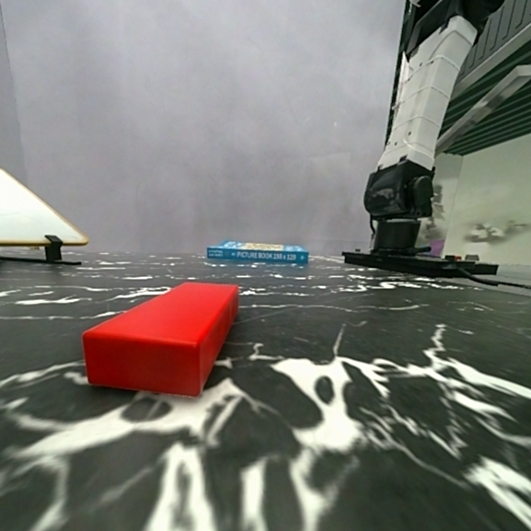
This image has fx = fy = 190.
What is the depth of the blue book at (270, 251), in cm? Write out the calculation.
Real size ≈ 19.6 cm
Opposite edges: (207, 248), (309, 254)
Apparent size = √((309 - 207)² + (254 - 248)²) = 102 px
Depth = focal length · real size / apparent size = 190 · 19.6 / 102 = 36.5 cm
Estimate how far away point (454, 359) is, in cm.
6.5
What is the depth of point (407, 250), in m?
0.316
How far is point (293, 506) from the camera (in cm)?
2.7
